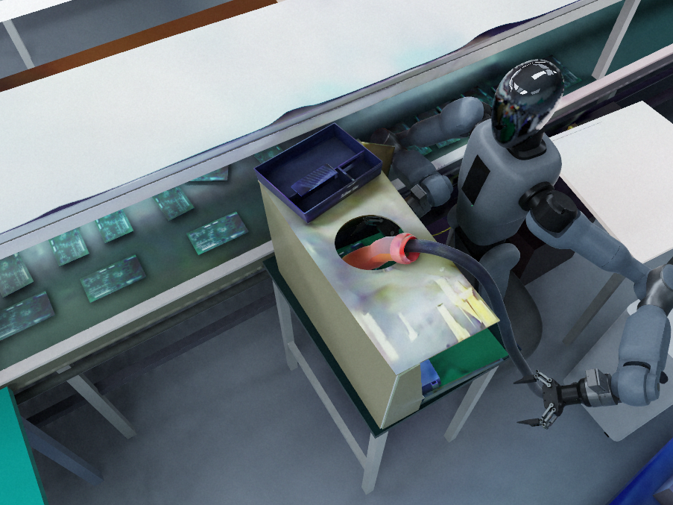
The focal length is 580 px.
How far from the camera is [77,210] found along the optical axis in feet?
4.62

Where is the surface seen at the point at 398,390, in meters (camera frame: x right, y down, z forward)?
(0.142, 0.316, 1.321)

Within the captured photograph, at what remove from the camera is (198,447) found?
2421 mm

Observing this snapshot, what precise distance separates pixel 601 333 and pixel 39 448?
93.86 inches

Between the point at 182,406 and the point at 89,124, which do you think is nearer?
the point at 89,124

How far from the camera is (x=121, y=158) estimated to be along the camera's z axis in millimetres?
1479

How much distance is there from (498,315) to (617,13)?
192.4 centimetres

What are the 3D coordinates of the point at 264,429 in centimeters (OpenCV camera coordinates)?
(-30.5, 75.4, 246.4)

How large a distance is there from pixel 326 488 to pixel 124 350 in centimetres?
100.9

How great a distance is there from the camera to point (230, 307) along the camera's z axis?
9.154 feet

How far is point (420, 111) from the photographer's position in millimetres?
2290

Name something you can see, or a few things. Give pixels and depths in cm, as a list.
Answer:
- green circuit board [94,290]: 182.6 cm
- conveyor belt [164,265]: 189.5 cm
- dark blue plastic tray [345,166]: 153.1 cm
- beige machine housing [401,298]: 133.9 cm
- tapered red-yellow cylinder [384,249]: 140.6 cm

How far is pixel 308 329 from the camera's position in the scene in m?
1.79

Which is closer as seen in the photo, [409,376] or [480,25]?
[409,376]

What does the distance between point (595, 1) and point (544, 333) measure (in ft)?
4.77

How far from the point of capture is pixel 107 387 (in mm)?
2102

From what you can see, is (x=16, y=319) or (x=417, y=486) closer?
(x=16, y=319)

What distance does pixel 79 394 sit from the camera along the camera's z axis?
2086 mm
